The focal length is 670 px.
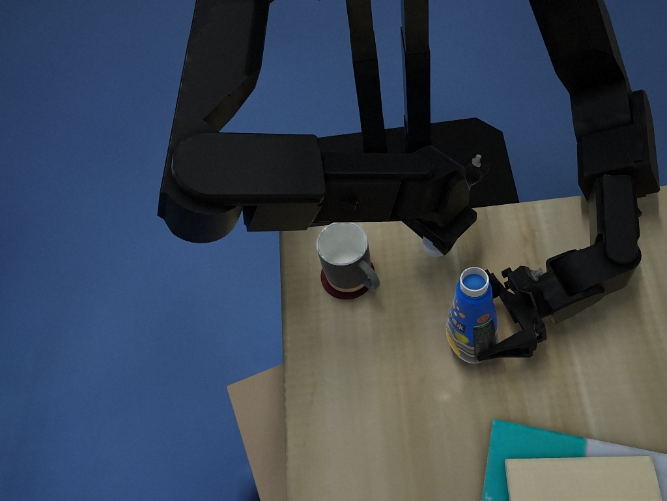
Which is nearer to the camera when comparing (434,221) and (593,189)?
(434,221)

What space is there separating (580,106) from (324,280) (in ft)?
1.638

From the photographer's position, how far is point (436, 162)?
85.6cm

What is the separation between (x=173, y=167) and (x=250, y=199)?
87 millimetres

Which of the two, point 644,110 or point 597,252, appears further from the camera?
point 644,110

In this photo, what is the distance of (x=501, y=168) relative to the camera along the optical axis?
175.9cm

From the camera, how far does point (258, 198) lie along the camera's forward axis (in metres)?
0.722

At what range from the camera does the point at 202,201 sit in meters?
0.712

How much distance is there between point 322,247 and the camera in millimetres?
1063

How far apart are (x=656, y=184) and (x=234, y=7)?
66.2 cm

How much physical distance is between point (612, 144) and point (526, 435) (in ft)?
1.478

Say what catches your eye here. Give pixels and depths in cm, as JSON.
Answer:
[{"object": "dark grey mug", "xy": [346, 270], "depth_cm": 102.5}, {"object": "dark red round coaster", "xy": [363, 290], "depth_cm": 109.8}, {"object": "blue bottle", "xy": [476, 297], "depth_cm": 83.4}]

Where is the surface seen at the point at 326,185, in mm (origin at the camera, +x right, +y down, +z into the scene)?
(-8, -76, 776)

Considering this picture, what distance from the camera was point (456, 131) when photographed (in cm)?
183.9

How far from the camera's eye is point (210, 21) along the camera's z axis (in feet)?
2.643

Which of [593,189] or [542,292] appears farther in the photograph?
[593,189]

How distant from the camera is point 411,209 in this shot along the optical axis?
83.9cm

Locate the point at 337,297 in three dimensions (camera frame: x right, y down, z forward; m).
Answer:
(0.006, 0.077, 1.099)
